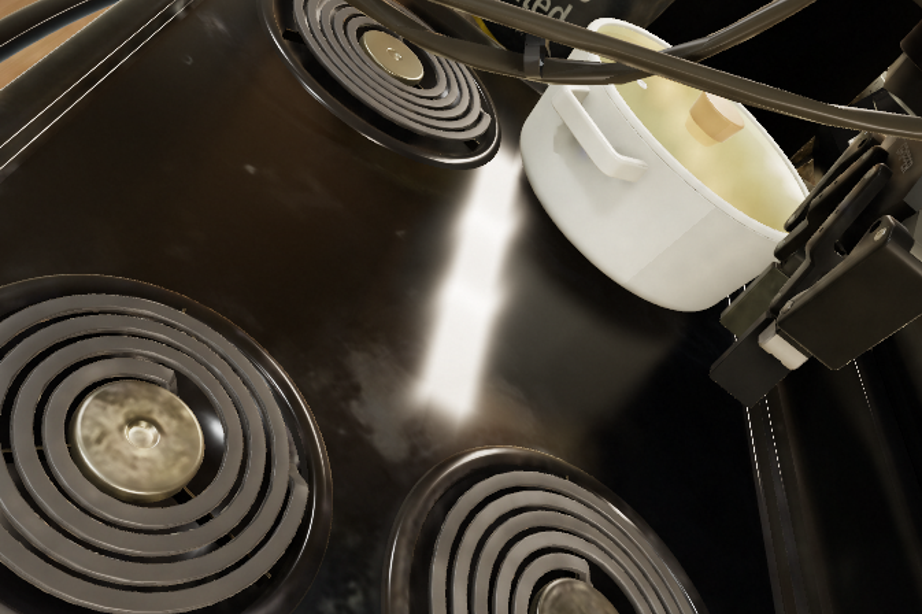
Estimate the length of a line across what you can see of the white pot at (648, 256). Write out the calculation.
Real size ≈ 21.1 cm
Edges: (530, 115), (731, 293)
Apparent size = √((731 − 530)² + (293 − 115)²) = 268 px
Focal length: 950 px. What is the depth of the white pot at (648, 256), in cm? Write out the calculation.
Distance = focal length × real size / apparent size = 950 × 21.1 / 268 = 74.8 cm
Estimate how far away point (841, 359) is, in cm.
33.4
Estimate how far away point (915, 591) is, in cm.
56.2
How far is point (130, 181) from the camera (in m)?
0.501
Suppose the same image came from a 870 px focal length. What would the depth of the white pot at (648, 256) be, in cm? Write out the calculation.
Distance = focal length × real size / apparent size = 870 × 21.1 / 268 = 68.5 cm
